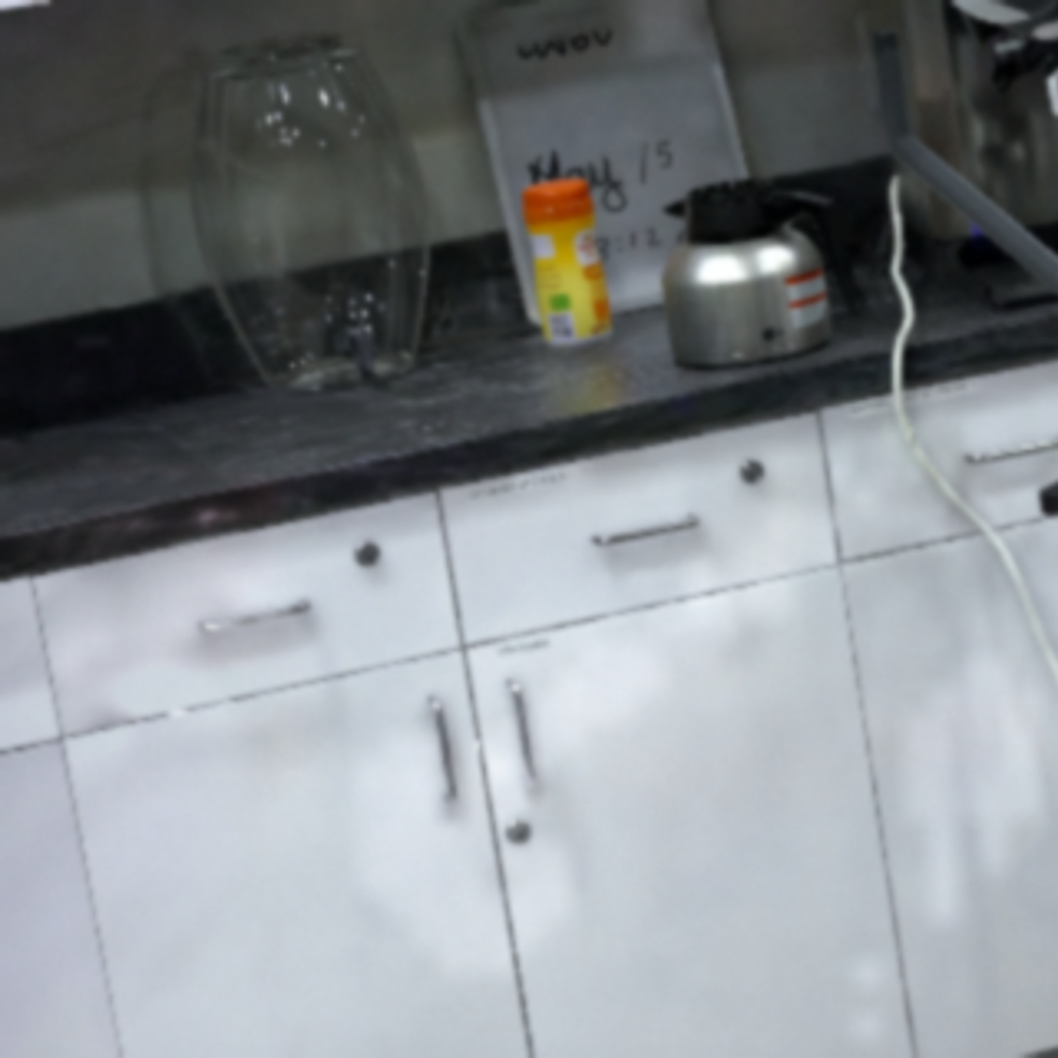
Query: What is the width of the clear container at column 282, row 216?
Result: Maybe 24 centimetres.
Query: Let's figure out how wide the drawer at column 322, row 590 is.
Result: Looks like 16 centimetres.
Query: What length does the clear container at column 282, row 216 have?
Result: I make the clear container at column 282, row 216 about 38 centimetres.
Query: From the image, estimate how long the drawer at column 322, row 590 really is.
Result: Probably 39 centimetres.
